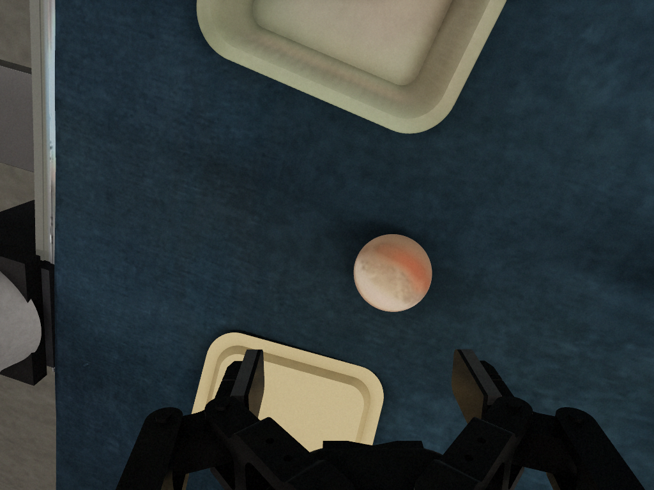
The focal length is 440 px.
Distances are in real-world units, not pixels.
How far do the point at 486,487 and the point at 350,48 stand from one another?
0.989ft

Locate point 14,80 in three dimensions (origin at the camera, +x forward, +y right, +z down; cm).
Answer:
(41.9, -30.1, -15.8)

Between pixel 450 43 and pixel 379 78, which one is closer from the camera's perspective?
pixel 450 43

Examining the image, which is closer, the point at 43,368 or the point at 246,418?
the point at 246,418

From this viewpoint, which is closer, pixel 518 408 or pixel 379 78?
pixel 518 408

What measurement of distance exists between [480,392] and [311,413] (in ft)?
0.990

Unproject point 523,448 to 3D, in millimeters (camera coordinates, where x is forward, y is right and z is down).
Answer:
(147, 66, 69)

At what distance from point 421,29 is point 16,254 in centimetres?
45.7

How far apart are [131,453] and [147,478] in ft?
0.042

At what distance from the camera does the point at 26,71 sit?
1.365 ft

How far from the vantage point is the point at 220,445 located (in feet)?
0.484

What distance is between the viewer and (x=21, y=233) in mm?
530

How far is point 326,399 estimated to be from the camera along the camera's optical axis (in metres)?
0.432

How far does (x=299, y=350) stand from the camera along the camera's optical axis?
0.445m

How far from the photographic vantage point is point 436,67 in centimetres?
30.0

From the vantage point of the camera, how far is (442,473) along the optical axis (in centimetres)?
11.2

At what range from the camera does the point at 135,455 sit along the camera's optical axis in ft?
0.419
